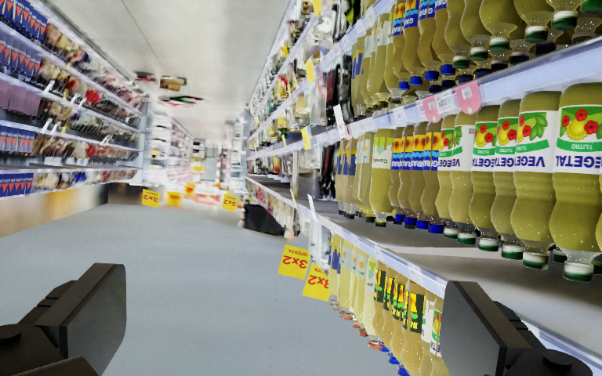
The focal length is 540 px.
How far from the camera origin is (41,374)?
7.8 cm

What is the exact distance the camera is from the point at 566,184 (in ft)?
2.227

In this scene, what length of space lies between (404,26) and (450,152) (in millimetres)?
442

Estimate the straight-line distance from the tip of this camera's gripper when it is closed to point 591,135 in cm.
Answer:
63.1

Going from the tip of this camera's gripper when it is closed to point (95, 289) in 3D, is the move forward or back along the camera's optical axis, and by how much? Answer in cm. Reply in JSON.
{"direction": "back", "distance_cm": 2.9}

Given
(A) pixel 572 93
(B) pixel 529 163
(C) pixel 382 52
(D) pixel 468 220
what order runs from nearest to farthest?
(A) pixel 572 93 < (B) pixel 529 163 < (D) pixel 468 220 < (C) pixel 382 52

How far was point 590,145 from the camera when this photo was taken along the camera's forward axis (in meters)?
0.659

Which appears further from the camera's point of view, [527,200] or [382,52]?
[382,52]

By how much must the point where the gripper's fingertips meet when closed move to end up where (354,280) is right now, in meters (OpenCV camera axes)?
(0.178, 0.270, 1.583)

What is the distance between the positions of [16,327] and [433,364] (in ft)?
3.427

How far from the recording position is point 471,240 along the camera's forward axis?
101.1 cm

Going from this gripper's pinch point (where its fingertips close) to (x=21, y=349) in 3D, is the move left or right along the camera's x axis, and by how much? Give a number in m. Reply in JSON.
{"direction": "left", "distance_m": 0.044}

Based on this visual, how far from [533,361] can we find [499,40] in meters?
0.935

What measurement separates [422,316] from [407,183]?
337 mm

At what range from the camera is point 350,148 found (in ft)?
6.282

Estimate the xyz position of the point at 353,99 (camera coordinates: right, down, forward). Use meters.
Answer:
(0.197, -0.328, 1.997)

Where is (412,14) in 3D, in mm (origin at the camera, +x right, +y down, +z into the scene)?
(278, -431, 1332)

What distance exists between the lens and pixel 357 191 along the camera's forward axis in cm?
181.1

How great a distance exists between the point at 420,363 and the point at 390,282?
248 millimetres

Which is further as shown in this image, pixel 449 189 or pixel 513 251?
pixel 449 189

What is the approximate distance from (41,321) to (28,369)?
0.019m

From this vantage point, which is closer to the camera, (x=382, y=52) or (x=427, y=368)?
(x=427, y=368)

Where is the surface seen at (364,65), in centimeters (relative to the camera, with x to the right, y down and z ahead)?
(21.3, -41.4, 180.9)

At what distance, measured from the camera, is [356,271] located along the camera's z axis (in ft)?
5.672

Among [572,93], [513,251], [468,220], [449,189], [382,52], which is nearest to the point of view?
[572,93]

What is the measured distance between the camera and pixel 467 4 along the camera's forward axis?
1.025m

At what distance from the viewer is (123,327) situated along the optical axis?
142 mm
